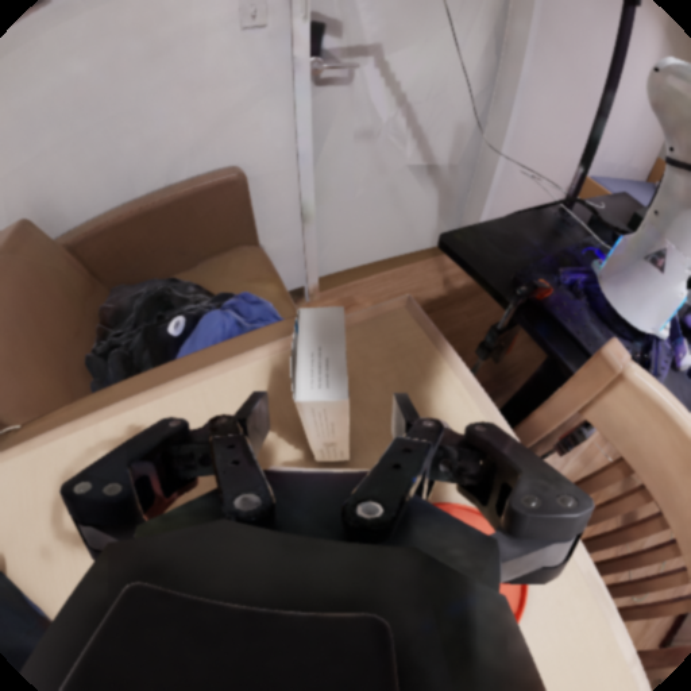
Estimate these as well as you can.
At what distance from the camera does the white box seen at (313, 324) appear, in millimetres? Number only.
191
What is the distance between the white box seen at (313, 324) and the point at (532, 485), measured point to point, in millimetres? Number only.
149
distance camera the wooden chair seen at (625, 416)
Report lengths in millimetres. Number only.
211
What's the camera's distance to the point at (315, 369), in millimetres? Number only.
172
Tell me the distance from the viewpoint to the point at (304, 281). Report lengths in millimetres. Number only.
1321
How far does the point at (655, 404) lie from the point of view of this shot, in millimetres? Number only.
182
